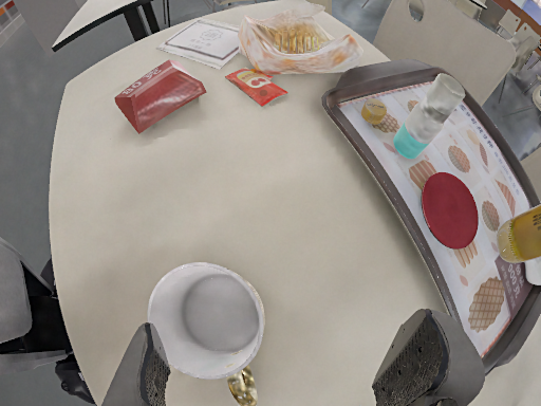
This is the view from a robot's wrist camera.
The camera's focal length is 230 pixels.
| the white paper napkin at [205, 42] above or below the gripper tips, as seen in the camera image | above |
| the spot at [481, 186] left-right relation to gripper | right |
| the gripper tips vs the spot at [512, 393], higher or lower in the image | higher |
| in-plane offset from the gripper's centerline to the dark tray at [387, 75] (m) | right 0.159, then up 0.132 |
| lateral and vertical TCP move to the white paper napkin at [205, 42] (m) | left 0.116, then up 0.193 |
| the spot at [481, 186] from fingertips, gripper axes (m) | right 0.272, then up 0.011, then forward 0.144 |
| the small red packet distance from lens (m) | 0.264 |
